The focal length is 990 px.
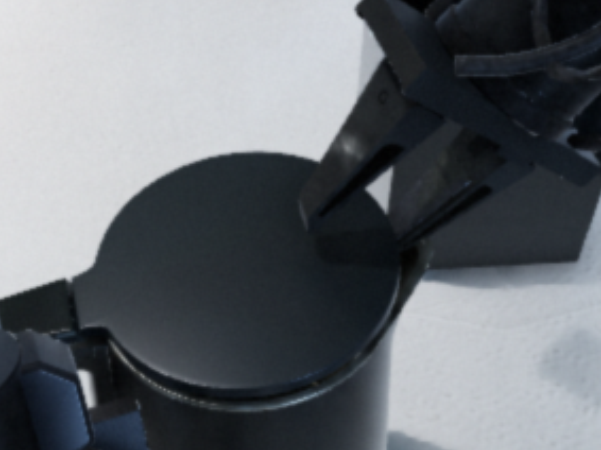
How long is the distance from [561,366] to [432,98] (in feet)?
1.028

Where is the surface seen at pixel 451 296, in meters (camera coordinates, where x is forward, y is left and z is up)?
(0.605, -0.093, -0.044)

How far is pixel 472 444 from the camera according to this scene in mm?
537

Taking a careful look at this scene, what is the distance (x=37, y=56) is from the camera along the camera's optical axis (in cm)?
74.8

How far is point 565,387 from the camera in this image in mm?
563

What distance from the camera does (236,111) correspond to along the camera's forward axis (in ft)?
2.341

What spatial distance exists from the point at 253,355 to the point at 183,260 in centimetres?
5.1

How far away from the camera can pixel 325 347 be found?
348 millimetres

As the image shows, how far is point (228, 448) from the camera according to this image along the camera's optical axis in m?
0.366

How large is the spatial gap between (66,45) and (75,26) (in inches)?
0.96

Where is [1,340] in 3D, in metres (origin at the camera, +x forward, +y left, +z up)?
(0.240, 0.070, -0.027)

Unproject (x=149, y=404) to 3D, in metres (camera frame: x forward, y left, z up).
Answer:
(0.364, 0.053, -0.064)

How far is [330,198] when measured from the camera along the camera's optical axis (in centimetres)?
35.2

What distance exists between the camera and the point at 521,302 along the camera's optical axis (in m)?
0.603

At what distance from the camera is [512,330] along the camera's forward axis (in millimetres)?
589
